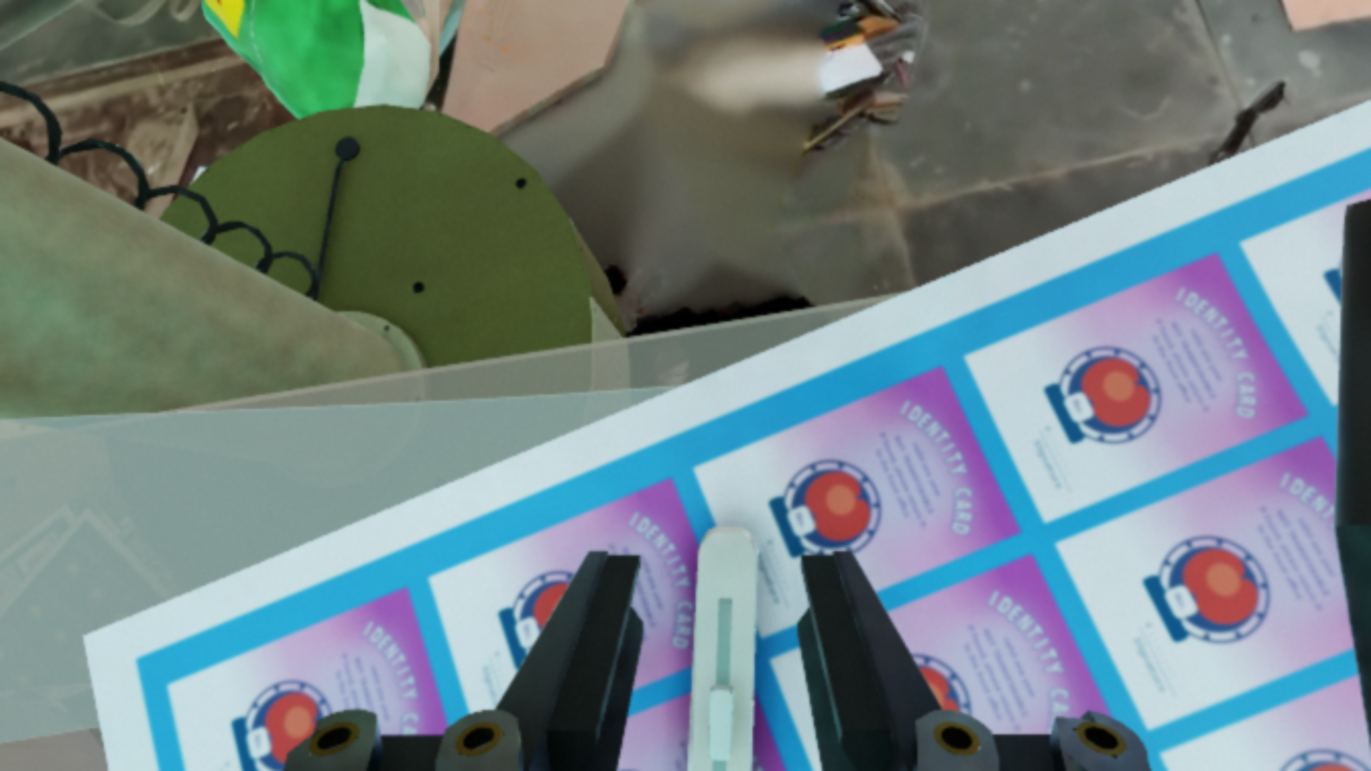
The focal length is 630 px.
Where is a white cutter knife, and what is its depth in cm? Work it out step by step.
Position in the image: (717, 651)
Endpoints: (687, 744), (752, 746)
Size in the image = √((752 - 687)² + (746 - 744)²) = 65 px
Real size ≈ 1.7 cm
Depth = focal length · real size / size in the image = 630 · 1.7 / 65 = 16.5 cm
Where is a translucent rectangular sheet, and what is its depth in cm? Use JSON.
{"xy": [255, 489], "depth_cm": 19.7}
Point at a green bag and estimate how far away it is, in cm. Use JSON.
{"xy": [297, 37], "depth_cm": 93.1}
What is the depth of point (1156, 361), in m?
0.178
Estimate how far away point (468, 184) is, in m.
0.702
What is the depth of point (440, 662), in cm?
18.2
